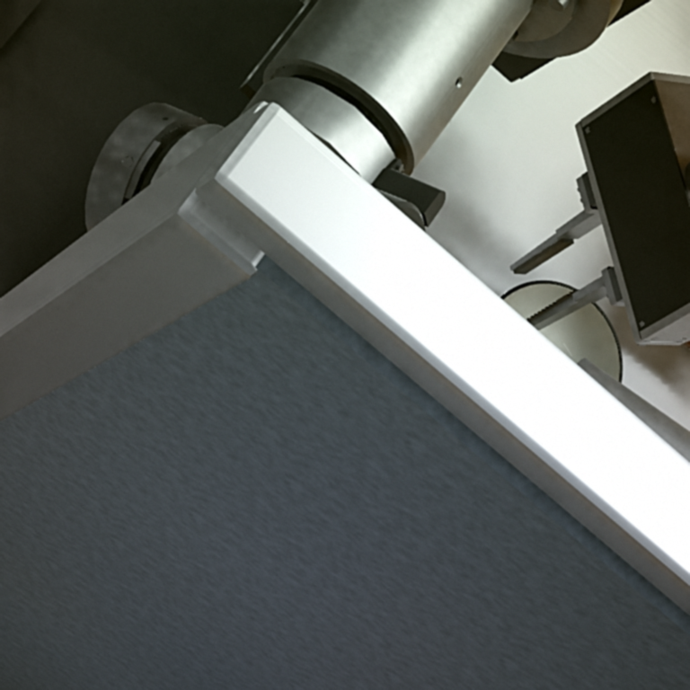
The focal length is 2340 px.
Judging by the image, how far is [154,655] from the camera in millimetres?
1169

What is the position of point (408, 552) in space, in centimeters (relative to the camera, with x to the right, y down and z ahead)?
(2.3, 7.4, 83.9)

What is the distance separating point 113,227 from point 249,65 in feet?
4.33

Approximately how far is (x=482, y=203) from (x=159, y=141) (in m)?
0.69

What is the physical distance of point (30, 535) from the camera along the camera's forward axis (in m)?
1.12

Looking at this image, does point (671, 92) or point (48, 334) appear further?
point (671, 92)

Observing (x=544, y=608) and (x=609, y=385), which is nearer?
(x=544, y=608)

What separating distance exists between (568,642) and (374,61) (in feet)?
1.05

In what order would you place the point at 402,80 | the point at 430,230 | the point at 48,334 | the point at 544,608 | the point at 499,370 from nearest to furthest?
the point at 499,370 < the point at 544,608 < the point at 48,334 < the point at 402,80 < the point at 430,230

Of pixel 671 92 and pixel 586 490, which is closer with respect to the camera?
pixel 586 490

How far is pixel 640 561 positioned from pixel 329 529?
6.46 inches

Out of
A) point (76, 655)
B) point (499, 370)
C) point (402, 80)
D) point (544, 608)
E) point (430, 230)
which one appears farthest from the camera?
point (430, 230)

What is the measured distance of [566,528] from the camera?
740 millimetres

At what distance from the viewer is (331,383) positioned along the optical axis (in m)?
0.75

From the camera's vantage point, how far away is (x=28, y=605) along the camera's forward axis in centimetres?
123.8

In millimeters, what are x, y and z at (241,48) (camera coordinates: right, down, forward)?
(-94, -269, 2124)

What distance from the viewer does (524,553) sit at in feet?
2.55

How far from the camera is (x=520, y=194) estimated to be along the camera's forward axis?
5.628 ft

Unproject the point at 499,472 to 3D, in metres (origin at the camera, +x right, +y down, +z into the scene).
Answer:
(0.049, 0.040, 0.735)

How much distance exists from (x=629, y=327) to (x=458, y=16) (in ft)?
2.33

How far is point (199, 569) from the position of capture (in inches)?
39.53

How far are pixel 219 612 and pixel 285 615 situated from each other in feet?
0.20

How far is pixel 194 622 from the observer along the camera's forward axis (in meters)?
1.08
